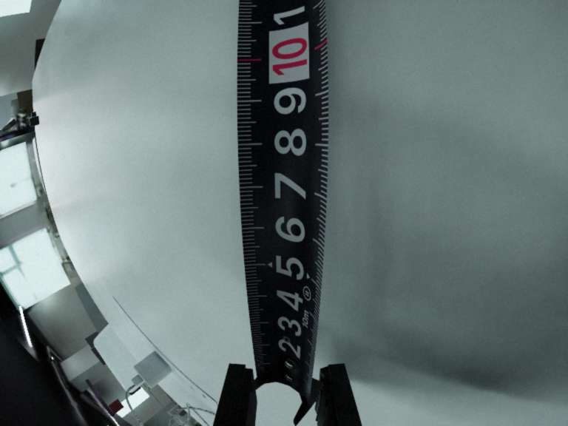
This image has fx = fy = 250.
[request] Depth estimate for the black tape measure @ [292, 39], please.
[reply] 1.8 inches
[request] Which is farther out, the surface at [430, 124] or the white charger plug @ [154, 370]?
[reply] the white charger plug @ [154, 370]
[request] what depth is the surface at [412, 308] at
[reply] 2.8 inches
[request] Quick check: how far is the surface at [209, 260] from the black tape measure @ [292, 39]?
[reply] 4.2 inches
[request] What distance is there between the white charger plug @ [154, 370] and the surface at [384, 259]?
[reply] 16.3 inches
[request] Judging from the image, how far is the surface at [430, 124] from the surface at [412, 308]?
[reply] 2.2 inches
